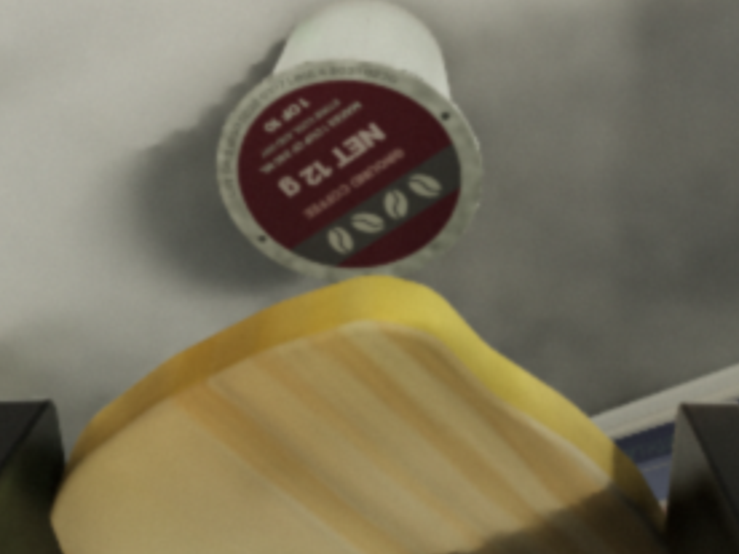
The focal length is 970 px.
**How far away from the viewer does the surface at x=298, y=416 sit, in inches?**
Somewhere near 3.9 inches.

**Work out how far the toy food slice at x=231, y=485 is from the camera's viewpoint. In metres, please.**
The toy food slice at x=231, y=485 sits about 0.107 metres away.

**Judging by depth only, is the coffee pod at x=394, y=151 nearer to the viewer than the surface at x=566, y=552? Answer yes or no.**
No

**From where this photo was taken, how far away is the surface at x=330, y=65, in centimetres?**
I'd say 16.8 centimetres.

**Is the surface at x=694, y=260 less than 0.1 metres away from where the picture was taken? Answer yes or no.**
No

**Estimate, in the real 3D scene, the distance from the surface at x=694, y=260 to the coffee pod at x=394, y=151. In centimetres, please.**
Roughly 10.6 centimetres in a straight line.

